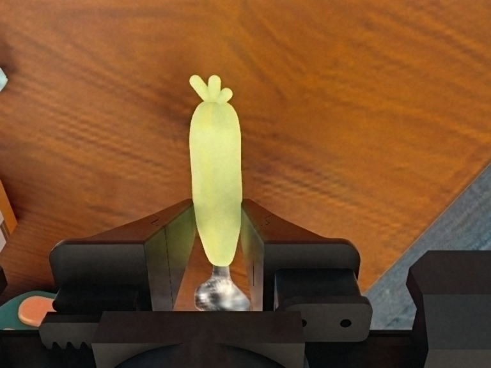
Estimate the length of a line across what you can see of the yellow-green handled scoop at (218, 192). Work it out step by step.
Real size ≈ 2.1 cm
Edge pixels: (192, 194), (242, 192)
Apparent size = sqrt((242 - 192)^2 + (194 - 192)^2) = 50 px
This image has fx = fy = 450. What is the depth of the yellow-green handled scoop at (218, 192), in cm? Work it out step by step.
Distance = focal length * real size / apparent size = 450 * 2.1 / 50 = 18.9 cm
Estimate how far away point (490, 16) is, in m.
0.190
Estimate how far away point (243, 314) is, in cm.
11.0
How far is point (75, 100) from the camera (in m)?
0.216
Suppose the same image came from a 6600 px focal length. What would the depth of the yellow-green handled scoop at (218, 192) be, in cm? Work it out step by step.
Distance = focal length * real size / apparent size = 6600 * 2.1 / 50 = 277.2 cm
